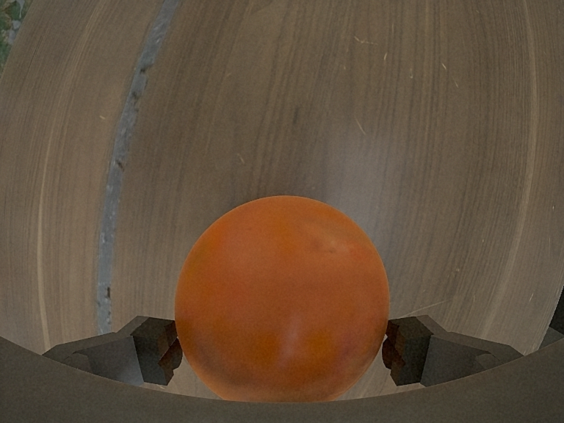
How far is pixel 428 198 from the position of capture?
188 millimetres

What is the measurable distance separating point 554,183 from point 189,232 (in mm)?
344

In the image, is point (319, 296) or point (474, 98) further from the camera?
point (474, 98)

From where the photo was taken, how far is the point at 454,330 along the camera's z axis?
195mm

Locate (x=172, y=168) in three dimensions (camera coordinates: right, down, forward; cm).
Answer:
(-8.2, -3.2, 19.6)

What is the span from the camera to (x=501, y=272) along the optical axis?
18.9 centimetres

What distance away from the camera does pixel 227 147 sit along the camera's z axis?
0.632ft

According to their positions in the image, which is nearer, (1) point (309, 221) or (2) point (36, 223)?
(1) point (309, 221)

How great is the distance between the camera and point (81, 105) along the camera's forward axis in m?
0.20

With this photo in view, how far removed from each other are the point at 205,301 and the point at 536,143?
11.66 inches

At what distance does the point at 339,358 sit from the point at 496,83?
0.26m

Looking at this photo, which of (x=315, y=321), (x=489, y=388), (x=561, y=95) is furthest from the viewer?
(x=561, y=95)

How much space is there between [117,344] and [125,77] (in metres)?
0.22

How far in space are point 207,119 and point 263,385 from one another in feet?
0.59

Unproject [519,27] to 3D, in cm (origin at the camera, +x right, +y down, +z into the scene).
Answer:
(25.1, -19.4, 16.8)

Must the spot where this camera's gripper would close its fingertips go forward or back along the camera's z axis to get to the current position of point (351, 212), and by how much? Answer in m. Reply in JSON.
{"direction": "forward", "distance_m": 0.105}

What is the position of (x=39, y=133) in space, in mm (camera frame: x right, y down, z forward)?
(-251, -81, 200)

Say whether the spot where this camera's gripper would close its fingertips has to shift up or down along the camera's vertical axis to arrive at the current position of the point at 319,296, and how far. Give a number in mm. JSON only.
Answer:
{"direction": "up", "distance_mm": 24}

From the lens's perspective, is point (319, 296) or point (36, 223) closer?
point (319, 296)

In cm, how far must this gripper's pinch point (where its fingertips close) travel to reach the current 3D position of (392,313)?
14.4

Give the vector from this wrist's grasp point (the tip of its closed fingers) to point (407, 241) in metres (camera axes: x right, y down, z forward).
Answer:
(0.093, -0.022, 0.105)

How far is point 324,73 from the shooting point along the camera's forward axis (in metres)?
0.18

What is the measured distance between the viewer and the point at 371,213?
0.627 feet

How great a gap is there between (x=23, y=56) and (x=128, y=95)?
0.22 m

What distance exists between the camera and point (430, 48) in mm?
178

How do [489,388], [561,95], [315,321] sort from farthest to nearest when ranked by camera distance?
[561,95]
[315,321]
[489,388]

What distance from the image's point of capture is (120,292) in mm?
206
